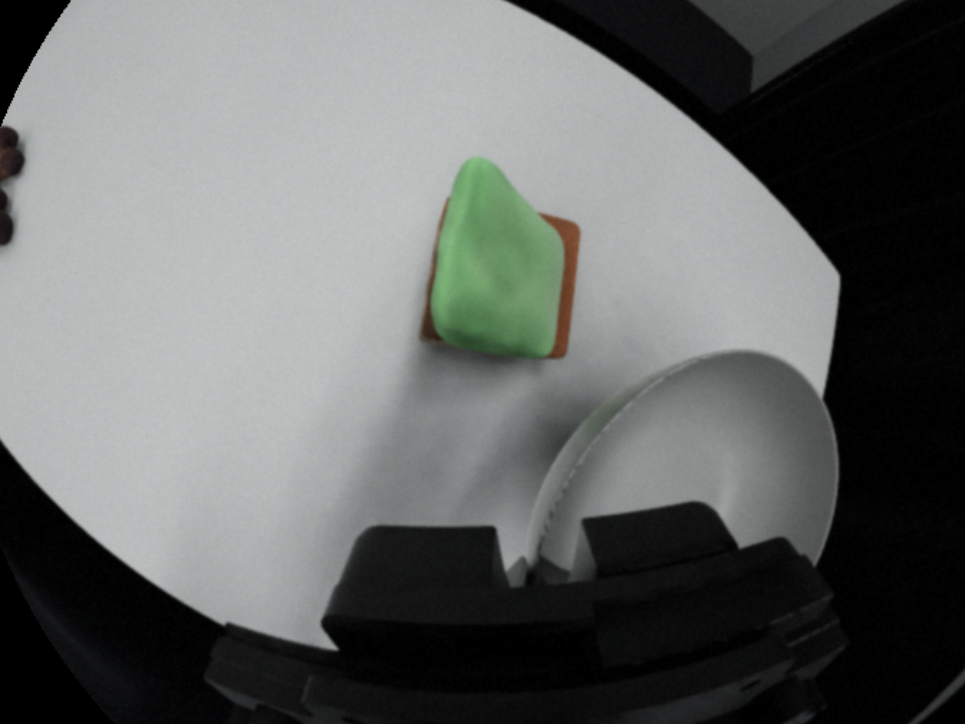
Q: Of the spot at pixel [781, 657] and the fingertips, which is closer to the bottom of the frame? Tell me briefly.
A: The spot at pixel [781, 657] is closer to the bottom edge than the fingertips.
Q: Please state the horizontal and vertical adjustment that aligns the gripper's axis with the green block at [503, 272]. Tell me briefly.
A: Approximately 1 centimeter to the left and 11 centimeters up.
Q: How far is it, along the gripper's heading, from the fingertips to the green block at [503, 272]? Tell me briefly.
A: 6 centimeters.
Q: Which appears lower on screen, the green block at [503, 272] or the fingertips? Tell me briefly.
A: In the picture, the fingertips appear lower than the green block at [503, 272].
